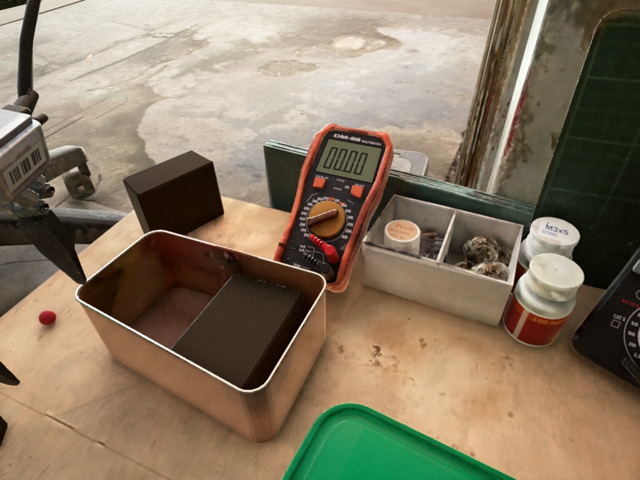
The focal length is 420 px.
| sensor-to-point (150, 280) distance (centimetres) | 44 |
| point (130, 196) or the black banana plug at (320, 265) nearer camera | black banana plug at (320, 265) |
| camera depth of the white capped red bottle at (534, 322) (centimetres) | 38 |
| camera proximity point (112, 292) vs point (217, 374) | point (217, 374) |
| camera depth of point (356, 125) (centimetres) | 109 |
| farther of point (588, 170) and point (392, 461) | point (588, 170) |
